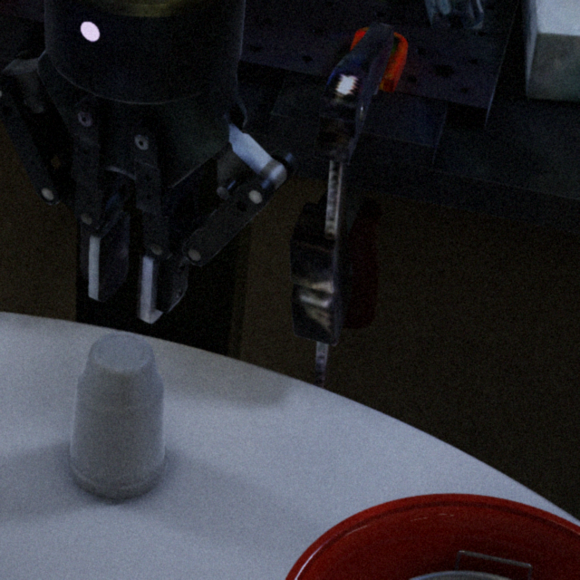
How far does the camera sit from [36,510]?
0.883m

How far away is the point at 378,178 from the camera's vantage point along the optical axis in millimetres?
914

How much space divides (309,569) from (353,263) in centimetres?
24.3

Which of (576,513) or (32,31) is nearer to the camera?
(32,31)

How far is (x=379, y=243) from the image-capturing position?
220.5 cm

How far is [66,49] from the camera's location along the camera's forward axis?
2.376 feet

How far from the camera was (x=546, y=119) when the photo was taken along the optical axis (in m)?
0.943

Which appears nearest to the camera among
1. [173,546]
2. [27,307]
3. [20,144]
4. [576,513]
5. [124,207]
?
[20,144]

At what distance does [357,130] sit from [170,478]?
18.0cm

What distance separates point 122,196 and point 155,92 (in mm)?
102

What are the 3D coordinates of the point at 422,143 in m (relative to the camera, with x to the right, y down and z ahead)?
(0.060, -0.066, 0.898)

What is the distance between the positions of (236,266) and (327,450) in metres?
0.174

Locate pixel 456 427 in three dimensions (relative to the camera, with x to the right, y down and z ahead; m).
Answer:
(0.167, 0.138, 1.997)

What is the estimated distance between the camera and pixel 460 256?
86.61 inches

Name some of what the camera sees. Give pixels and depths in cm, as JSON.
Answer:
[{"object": "grey container", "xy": [133, 388], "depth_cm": 85.6}]

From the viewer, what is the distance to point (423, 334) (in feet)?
6.881

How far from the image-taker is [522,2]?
3.316 feet

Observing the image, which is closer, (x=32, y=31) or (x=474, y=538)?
(x=474, y=538)
